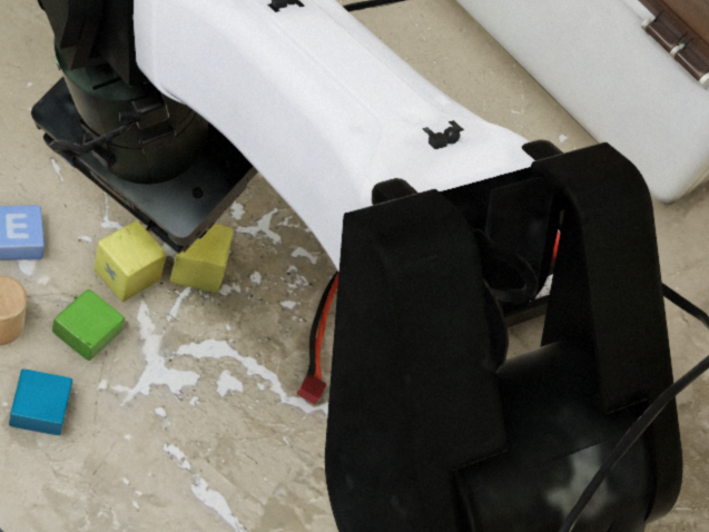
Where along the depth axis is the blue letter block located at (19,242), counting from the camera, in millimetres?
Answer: 914 millimeters.
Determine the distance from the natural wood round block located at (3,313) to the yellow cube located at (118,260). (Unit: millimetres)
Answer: 75 millimeters.
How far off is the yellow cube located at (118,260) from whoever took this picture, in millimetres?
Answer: 905 millimeters.
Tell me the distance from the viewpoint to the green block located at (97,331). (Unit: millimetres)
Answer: 893 millimeters.
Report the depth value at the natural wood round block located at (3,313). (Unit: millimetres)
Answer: 869 millimeters.
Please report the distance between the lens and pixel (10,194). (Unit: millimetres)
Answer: 950 millimeters.
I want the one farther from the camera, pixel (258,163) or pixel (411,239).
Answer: Pixel (258,163).
